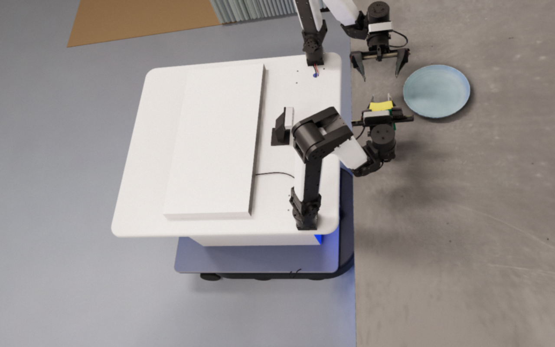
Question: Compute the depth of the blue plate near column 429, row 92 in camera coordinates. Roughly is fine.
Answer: 1.7 metres

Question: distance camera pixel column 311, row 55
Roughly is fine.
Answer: 1.8 metres

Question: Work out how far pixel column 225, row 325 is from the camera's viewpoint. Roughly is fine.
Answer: 2.3 metres

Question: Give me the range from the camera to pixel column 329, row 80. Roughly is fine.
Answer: 1.8 metres

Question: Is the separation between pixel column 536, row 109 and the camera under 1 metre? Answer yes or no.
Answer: No

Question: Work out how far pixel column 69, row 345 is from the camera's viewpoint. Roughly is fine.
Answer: 2.4 metres

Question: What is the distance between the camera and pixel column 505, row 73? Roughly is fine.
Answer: 1.7 metres

